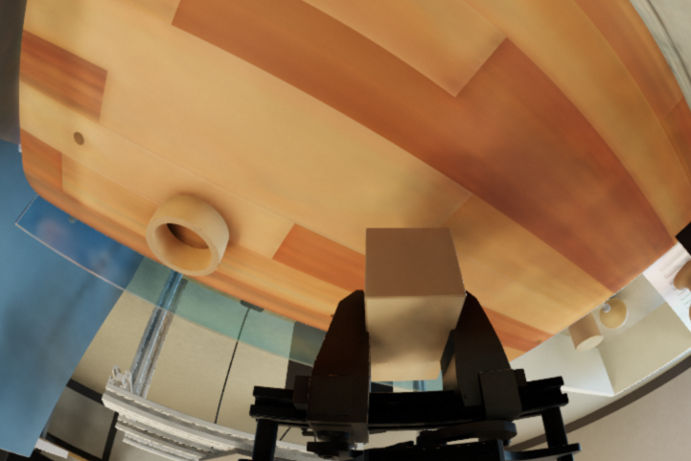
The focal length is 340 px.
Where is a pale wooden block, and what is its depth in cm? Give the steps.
Pixel: (403, 330)
Edge pixels: (365, 305), (463, 303)
Apparent size = sqrt((463 - 365)**2 + (305 - 303)**2) = 98 px
True size ~ 2.8 cm
Distance = focal length * true size / apparent size = 340 * 2.8 / 98 = 9.7 cm
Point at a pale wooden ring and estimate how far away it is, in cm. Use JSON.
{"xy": [194, 217], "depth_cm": 14.1}
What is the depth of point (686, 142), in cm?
12.7
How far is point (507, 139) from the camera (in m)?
0.132
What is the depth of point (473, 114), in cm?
12.5
